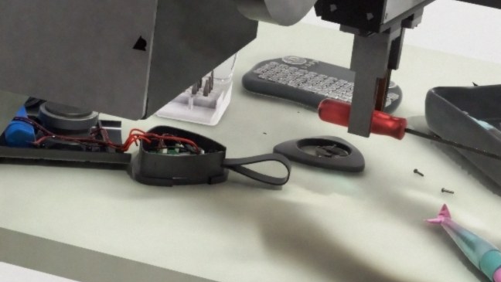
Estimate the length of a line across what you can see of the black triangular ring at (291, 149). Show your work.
True size ≈ 7.1 cm
Edges: (277, 143), (364, 158)
Size in the image = √((364 - 277)² + (158 - 143)²) = 88 px
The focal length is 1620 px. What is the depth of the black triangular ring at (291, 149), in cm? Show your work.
Distance = focal length · true size / size in the image = 1620 · 7.1 / 88 = 130.7 cm
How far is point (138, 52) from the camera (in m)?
0.671
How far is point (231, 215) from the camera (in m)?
1.165
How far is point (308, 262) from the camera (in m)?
1.104
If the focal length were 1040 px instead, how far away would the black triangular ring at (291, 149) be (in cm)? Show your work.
Distance = focal length · true size / size in the image = 1040 · 7.1 / 88 = 83.9 cm
